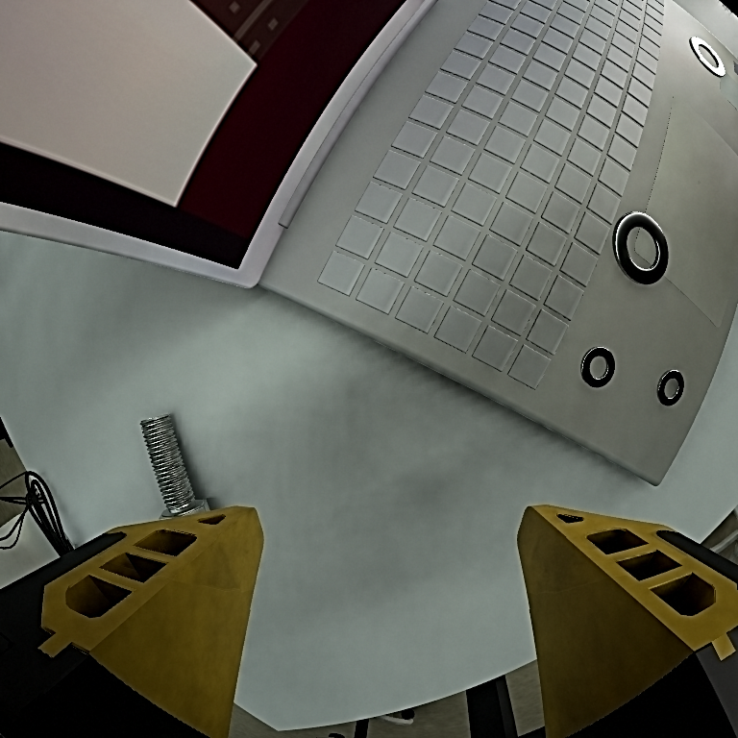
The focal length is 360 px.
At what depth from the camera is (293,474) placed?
0.611ft

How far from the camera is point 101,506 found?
0.210 metres

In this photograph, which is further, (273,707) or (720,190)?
(273,707)

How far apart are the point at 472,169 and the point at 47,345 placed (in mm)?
303

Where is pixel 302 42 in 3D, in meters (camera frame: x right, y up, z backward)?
(-0.024, 0.117, -0.090)

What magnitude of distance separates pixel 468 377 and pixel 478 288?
0.039 m

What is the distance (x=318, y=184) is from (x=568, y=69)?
14.9cm

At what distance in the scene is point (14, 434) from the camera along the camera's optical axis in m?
0.216

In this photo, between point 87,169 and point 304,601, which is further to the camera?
point 304,601

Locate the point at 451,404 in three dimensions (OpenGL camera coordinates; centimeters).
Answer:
(4.0, -1.7, -17.2)

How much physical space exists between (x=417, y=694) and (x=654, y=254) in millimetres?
348

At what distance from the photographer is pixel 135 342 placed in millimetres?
186

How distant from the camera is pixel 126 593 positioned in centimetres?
4.2

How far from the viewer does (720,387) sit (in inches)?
6.03

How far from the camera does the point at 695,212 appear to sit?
0.418 ft

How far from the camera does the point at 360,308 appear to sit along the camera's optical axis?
0.153m

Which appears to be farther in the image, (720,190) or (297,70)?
(720,190)
